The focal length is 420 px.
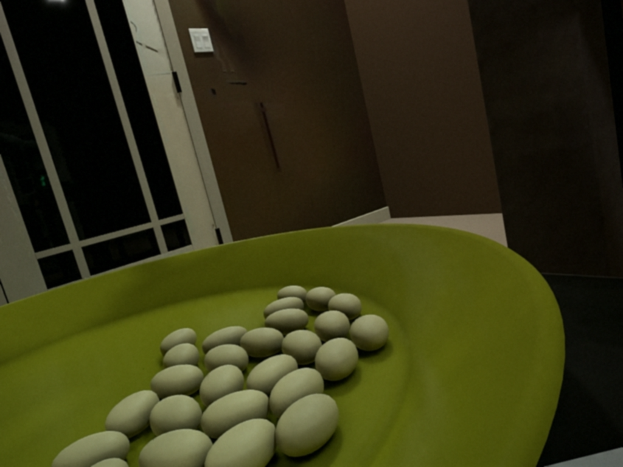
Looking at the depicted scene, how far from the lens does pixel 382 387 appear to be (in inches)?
3.01

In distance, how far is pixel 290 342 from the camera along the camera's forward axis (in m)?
0.09

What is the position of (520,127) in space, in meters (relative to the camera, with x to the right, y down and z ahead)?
(0.158, -0.080, 0.322)

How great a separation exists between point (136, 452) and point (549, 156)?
32.6 cm

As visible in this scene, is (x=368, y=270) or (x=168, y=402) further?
(x=368, y=270)

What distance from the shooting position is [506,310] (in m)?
0.06

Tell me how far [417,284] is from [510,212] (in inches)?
11.14

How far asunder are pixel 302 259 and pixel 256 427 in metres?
0.10

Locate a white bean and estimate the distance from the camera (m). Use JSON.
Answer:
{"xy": [368, 335], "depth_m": 0.089}

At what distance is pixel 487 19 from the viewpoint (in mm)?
319

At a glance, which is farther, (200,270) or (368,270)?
(200,270)

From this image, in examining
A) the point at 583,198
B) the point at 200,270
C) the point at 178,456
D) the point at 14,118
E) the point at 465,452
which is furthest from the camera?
the point at 14,118

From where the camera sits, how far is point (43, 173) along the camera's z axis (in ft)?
5.82

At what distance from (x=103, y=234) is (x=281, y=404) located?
2.06m

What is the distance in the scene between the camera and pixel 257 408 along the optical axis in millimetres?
71

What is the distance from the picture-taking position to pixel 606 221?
0.30m

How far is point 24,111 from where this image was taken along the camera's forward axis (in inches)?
68.36

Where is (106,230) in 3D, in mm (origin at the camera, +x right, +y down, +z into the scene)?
(-924, -12, 1911)
